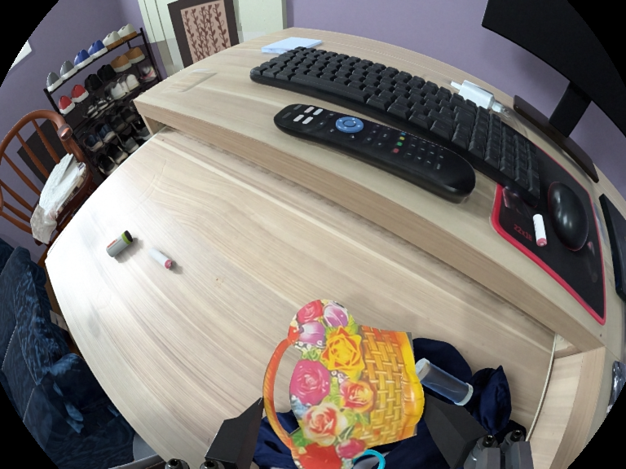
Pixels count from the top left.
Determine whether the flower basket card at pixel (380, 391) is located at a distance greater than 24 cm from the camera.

no

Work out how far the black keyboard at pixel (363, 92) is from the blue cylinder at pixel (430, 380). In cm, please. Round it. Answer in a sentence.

The real-world distance between the black keyboard at pixel (363, 92) and the blue cylinder at pixel (430, 380) is approximately 28 cm.

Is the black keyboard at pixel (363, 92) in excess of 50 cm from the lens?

no

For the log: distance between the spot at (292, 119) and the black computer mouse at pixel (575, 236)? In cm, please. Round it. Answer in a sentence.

The 3D distance between the spot at (292, 119) and the black computer mouse at pixel (575, 236) comes to 31 cm.

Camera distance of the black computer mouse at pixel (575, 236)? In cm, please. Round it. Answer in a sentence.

In camera coordinates, the black computer mouse at pixel (575, 236) has a depth of 13 cm.

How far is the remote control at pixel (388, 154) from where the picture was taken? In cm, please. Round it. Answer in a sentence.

The image puts the remote control at pixel (388, 154) at a depth of 17 cm.

